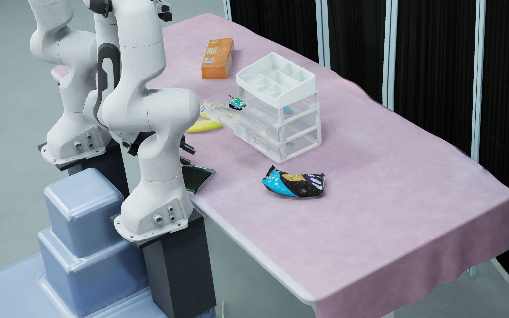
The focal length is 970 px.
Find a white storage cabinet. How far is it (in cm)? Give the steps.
Position in the image: (254, 124)
Edges: (236, 78), (321, 135)
Size in the image = √((321 - 236)² + (135 - 78)²) = 102 px
Actual size ≈ 31.1 cm
Depth = focal length × actual size / size in the image = 970 × 31.1 / 102 = 295.8 cm
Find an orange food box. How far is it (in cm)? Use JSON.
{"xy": [214, 59], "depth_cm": 337.9}
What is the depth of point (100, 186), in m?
2.84
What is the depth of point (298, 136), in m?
2.88
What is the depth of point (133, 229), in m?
2.63
